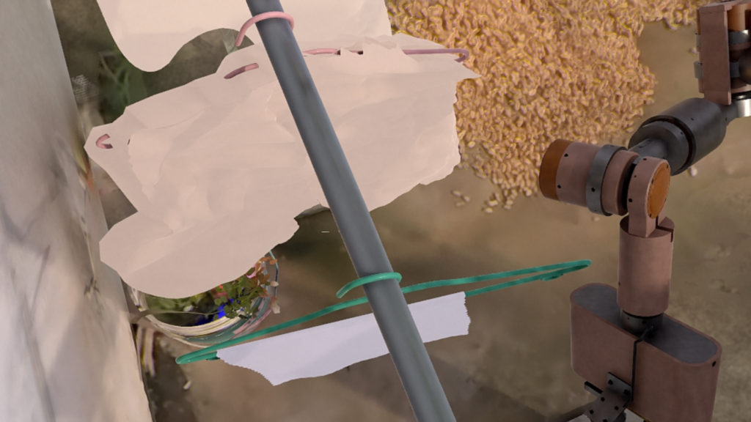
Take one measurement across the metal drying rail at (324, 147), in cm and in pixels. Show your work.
True span ≈ 3.0 cm
Edge pixels: (308, 154), (338, 141)
Span in pixels = √((338 − 308)² + (154 − 141)²) = 33 px
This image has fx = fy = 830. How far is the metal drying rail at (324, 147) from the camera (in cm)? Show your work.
Depth = focal length × true span ÷ span in pixels = 830 × 3.0 ÷ 33 = 75.5 cm
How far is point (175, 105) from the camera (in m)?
0.891
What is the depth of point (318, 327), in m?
0.913
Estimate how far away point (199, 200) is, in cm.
104.7
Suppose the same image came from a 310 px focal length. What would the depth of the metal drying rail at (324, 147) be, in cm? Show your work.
Depth = focal length × true span ÷ span in pixels = 310 × 3.0 ÷ 33 = 28.2 cm
